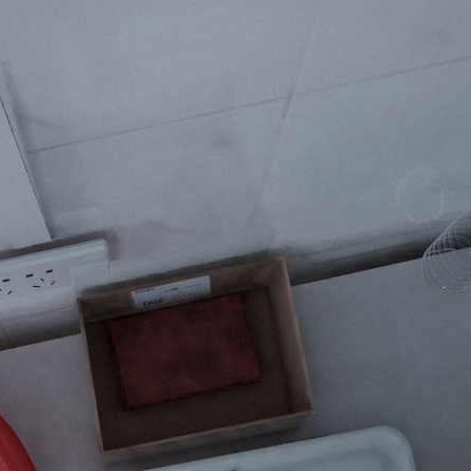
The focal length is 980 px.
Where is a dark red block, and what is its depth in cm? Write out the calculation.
Location: (143, 363)
Endpoints: (113, 367), (251, 336)
Apparent span = √((251 − 113)² + (367 − 336)²) = 141 px
Real span ≈ 14.4 cm
Depth = focal length × real span / apparent span = 980 × 14.4 / 141 = 100.1 cm
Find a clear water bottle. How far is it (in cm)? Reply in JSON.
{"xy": [464, 240], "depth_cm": 92.0}
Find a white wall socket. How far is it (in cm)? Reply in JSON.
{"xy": [42, 272], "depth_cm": 81.6}
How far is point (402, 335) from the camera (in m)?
1.032
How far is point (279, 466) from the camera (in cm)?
91.0
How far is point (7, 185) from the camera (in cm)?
66.8
